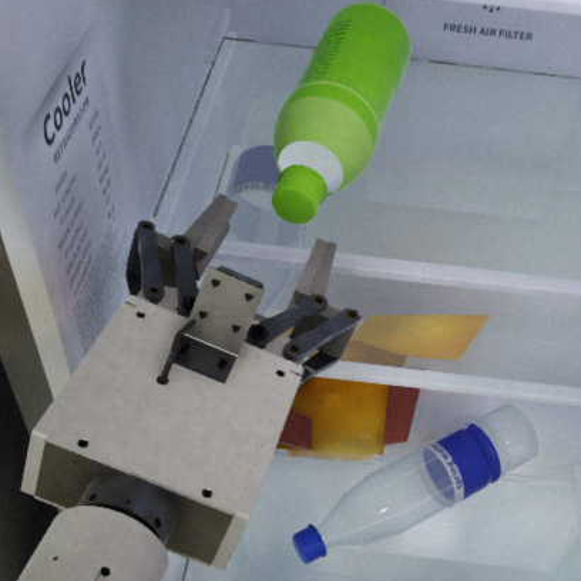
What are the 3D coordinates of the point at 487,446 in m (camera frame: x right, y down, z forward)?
(0.209, 0.165, 0.867)

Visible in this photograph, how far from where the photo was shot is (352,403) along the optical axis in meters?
0.895

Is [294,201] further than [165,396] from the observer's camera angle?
Yes

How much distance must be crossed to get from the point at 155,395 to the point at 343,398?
1.836 feet

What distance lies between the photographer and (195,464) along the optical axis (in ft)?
1.107

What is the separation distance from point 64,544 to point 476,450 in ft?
2.077

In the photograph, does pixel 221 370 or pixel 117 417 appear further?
pixel 221 370

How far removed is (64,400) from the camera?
0.342 m

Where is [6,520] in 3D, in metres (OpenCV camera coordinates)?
(-0.221, 0.181, 0.672)

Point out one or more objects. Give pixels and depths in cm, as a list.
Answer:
- clear water bottle (514,437): 87.9 cm
- green drink bottle (359,40): 61.4 cm

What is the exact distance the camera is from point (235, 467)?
0.342 meters

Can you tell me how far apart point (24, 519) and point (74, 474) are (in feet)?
1.361

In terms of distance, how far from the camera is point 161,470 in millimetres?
331

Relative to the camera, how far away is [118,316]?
386 mm

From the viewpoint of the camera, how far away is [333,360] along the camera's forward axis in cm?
45.7

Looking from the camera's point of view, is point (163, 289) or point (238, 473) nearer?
point (238, 473)

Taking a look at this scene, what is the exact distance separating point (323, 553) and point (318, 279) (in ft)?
1.432

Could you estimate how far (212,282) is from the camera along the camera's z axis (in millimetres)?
378
